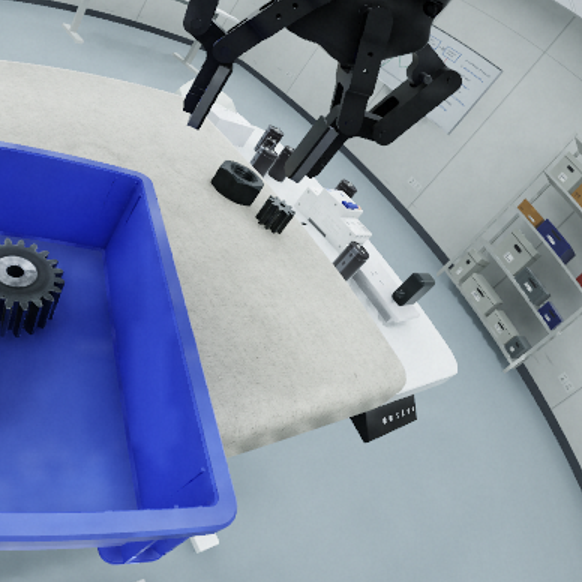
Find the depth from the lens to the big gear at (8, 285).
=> 17.0 centimeters.
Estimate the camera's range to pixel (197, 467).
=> 13.8 centimeters.
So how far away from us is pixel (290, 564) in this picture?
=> 101.7 centimeters.
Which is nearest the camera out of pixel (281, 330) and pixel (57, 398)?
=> Pixel (57, 398).
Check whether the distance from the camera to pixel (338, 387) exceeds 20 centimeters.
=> Yep.
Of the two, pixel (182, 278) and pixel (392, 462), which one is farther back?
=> Pixel (392, 462).
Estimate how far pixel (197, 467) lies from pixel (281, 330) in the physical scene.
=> 18.4 centimeters.
